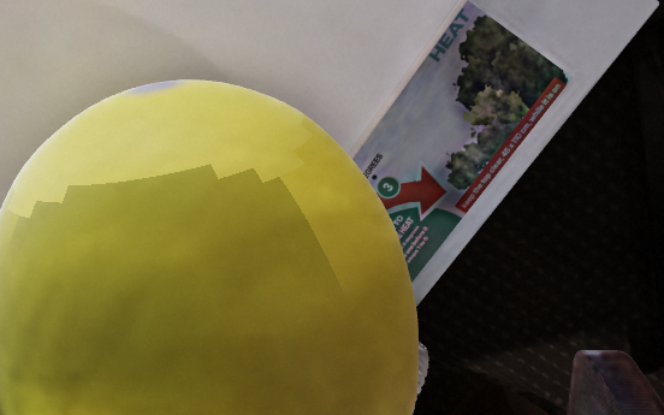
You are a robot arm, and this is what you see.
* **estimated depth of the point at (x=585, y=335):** 104.6 cm
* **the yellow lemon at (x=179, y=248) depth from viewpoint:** 7.1 cm
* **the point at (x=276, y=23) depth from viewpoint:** 11.3 cm
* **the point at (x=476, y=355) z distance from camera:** 105.8 cm
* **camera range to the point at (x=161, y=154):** 7.4 cm
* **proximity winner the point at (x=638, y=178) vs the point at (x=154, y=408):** the point at (x=154, y=408)
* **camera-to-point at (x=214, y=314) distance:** 7.1 cm
